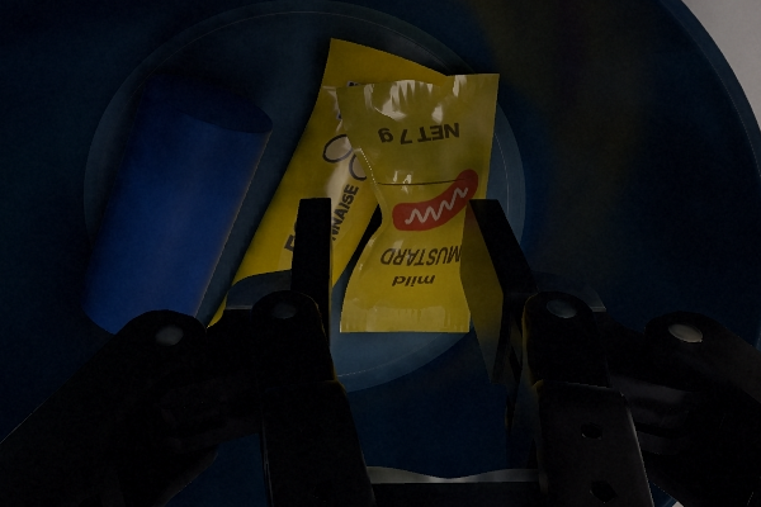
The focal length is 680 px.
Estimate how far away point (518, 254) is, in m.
0.133
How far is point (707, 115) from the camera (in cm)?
11.5
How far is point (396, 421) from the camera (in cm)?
19.7
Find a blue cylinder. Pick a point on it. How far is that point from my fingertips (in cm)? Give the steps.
Where the fingertips would meet: at (396, 235), depth ≈ 15.9 cm
Blue cylinder: at (195, 197), depth ≈ 15.0 cm
Ahead = object depth − fingertip depth = 15.0 − 15.9 = -0.9 cm
Right of the fingertips ≈ -4.5 cm
Down from the fingertips ≈ -0.9 cm
Total distance = √(ahead² + right² + down²) = √((-0.9)² + (-4.5)² + (-0.9)²) = 4.7 cm
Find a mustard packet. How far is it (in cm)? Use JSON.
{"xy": [396, 142], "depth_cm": 16.4}
